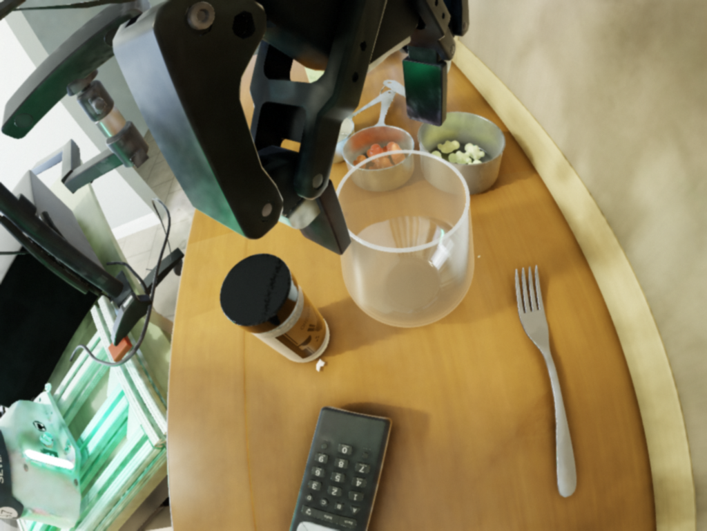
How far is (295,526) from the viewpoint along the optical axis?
0.154m

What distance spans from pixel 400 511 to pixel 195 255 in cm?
30.5

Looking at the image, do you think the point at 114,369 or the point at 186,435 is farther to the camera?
the point at 114,369

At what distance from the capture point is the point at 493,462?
0.572 feet

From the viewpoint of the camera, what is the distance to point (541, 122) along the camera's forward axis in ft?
0.838

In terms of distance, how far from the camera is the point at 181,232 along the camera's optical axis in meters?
1.651

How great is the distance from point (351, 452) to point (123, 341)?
1.149ft

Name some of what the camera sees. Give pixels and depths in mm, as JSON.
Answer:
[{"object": "glass cup", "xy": [405, 279], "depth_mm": 160}, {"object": "black remote", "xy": [337, 467], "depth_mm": 171}, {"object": "silver utensil", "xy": [529, 321], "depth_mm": 216}]

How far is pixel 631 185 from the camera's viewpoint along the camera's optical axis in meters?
0.160

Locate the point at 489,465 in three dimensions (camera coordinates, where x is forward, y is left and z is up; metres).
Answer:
(0.174, -0.091, -0.134)

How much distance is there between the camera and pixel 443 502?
0.167 metres

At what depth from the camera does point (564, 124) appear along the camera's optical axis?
0.724 ft

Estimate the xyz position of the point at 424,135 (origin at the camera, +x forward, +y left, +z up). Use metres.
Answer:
(0.300, -0.072, 0.131)

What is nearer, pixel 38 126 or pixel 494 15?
pixel 494 15

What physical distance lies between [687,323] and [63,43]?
48.2 cm

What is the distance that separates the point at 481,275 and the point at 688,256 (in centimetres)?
16.1

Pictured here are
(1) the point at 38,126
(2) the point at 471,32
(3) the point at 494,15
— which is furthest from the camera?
(1) the point at 38,126

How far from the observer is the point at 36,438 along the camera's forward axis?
234 mm
